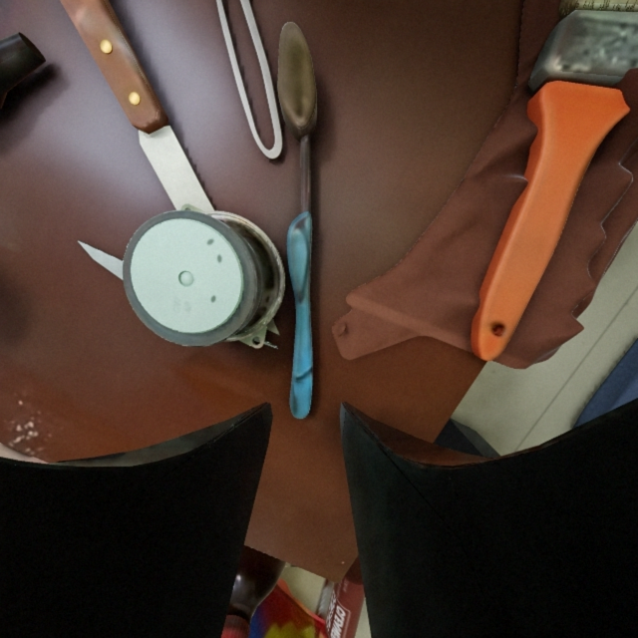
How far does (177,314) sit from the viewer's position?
0.338ft

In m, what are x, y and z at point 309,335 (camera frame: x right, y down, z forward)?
(-0.006, 0.010, 0.137)

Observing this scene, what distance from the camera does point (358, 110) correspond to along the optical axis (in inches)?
4.87

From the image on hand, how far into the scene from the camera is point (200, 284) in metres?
0.10

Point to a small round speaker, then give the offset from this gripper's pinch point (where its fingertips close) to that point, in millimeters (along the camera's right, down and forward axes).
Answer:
(231, 264), offset (-32, -63, -10)

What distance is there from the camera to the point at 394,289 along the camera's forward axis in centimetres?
13.9

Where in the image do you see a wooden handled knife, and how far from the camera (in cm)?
(181, 183), 12.7 cm

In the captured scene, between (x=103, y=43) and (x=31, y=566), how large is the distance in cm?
19.4

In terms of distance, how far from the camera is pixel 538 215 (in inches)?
4.61

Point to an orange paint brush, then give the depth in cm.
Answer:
[570, 94], 10.8 cm

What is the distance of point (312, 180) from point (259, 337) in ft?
0.32

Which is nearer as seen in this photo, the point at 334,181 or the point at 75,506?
the point at 75,506

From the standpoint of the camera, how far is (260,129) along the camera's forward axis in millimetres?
126

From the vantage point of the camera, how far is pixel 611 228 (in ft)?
0.41

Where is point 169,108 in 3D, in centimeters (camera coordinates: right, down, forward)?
(-8.3, -11.7, 12.4)

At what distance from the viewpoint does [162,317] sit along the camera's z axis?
0.10m

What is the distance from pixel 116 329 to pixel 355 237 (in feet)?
0.54

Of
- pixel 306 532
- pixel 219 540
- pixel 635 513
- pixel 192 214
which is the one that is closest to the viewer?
pixel 635 513

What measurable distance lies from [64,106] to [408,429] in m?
0.29

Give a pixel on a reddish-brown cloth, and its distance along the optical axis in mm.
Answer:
(432, 301), 136 mm

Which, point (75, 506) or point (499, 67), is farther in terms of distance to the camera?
point (499, 67)
